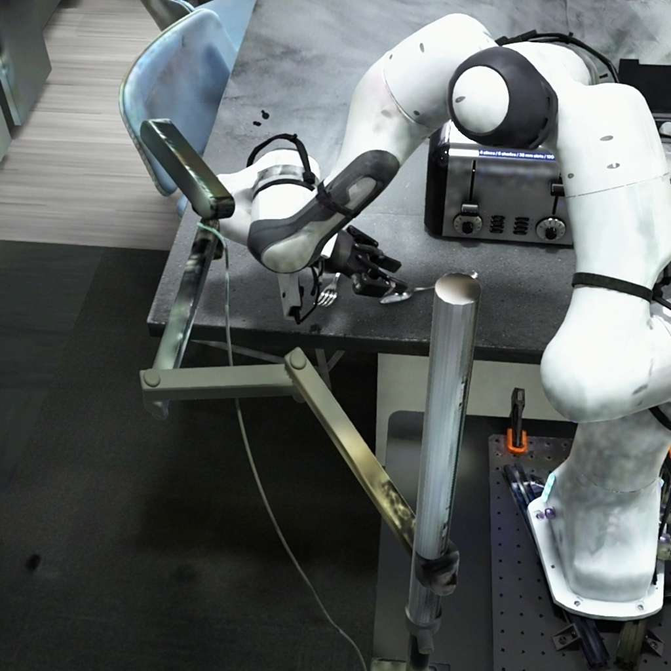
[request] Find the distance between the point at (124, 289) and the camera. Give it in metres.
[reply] 2.96 meters.
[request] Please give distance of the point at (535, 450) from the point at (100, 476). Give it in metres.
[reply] 1.42 meters.
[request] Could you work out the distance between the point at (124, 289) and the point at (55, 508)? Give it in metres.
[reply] 0.79 meters.
